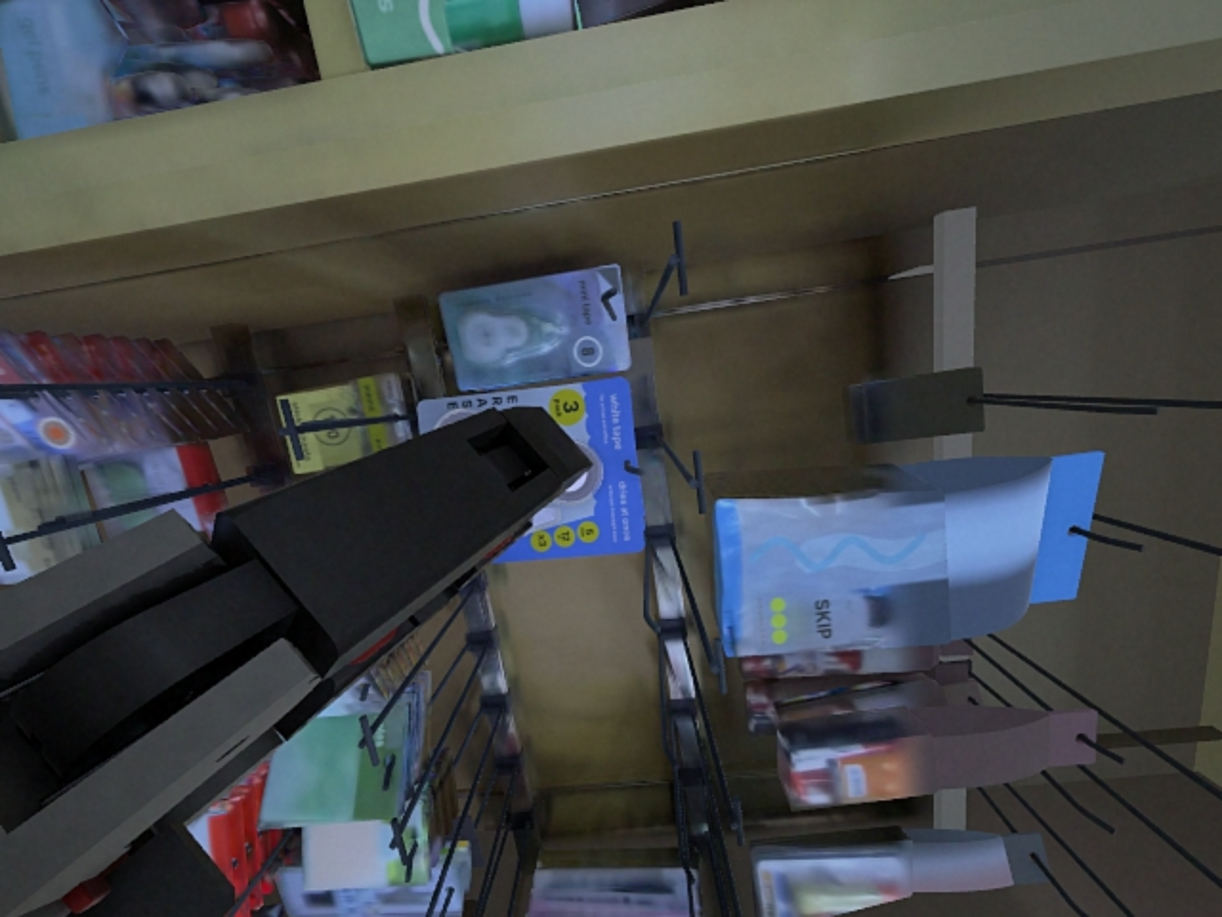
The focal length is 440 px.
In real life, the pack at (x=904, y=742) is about 9.6 inches long.
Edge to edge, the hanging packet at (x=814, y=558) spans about 5.3 inches.
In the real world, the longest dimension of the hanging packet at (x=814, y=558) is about 11.2 inches.
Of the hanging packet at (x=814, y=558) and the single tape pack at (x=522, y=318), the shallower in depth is the hanging packet.
